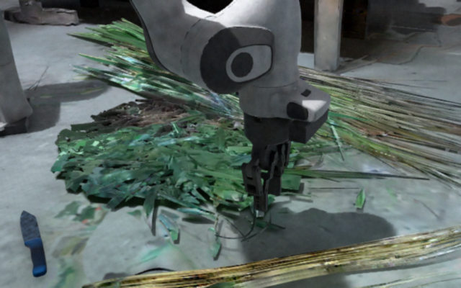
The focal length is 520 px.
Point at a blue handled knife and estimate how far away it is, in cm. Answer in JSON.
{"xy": [27, 228], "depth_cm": 90.1}
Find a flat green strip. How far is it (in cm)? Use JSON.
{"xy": [359, 198], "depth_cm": 95.9}
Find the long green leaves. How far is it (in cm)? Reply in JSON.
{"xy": [158, 74], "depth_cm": 149.9}
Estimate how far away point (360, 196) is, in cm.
96.5
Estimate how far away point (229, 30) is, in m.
0.635
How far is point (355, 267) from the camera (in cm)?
78.6
